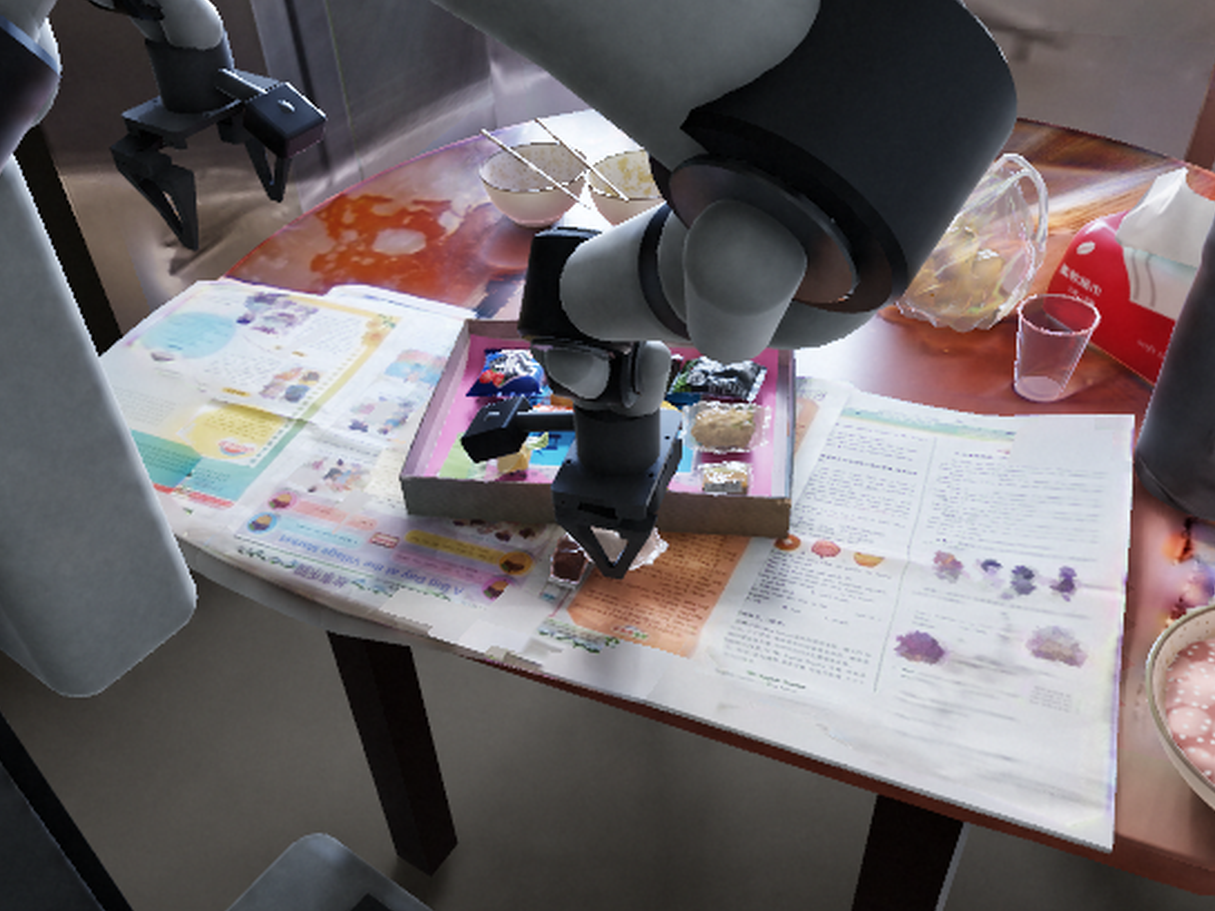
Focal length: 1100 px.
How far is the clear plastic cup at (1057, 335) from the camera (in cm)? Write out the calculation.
Actual size ≈ 8.8 cm
Opposite edges: (1053, 400), (1060, 294)
Size in pixels = sqrt((1060 - 1053)^2 + (400 - 294)^2) = 106 px
Depth = focal length * actual size / size in pixels = 1100 * 8.8 / 106 = 91.3 cm
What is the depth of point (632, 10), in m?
0.285
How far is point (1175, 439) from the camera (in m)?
0.797
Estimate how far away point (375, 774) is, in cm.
137.2
